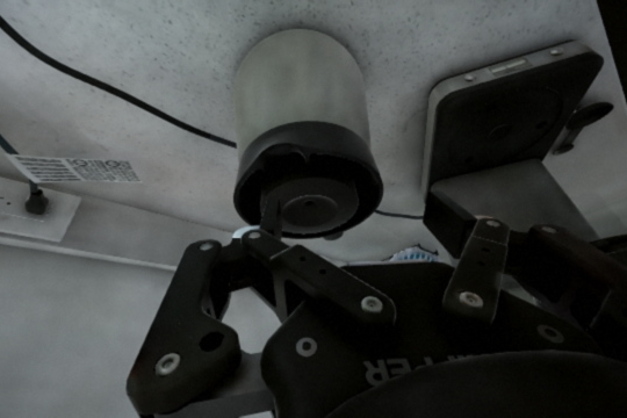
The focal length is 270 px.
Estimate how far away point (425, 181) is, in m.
0.46
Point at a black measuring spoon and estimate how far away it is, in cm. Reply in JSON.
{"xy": [575, 124], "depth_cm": 40.9}
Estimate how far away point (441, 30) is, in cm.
28.9
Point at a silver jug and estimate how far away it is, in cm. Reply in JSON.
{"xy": [274, 98], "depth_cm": 22.3}
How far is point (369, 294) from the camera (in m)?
0.07
